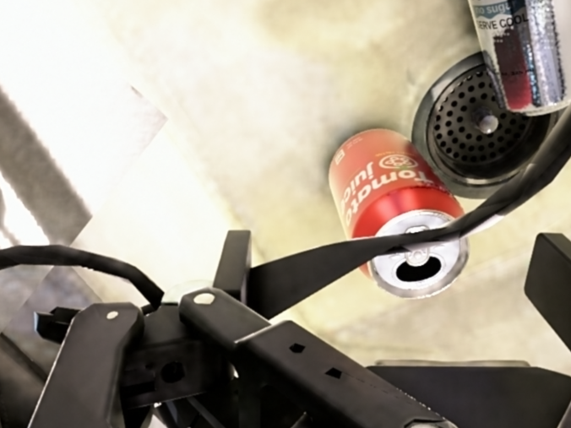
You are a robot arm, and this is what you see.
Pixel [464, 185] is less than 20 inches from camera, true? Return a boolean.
True

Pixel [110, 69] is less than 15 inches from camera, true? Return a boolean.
True

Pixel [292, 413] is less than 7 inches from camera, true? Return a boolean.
True

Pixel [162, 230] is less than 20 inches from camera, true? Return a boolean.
True

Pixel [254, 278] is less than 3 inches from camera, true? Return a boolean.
False

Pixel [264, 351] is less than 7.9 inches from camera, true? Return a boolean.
True

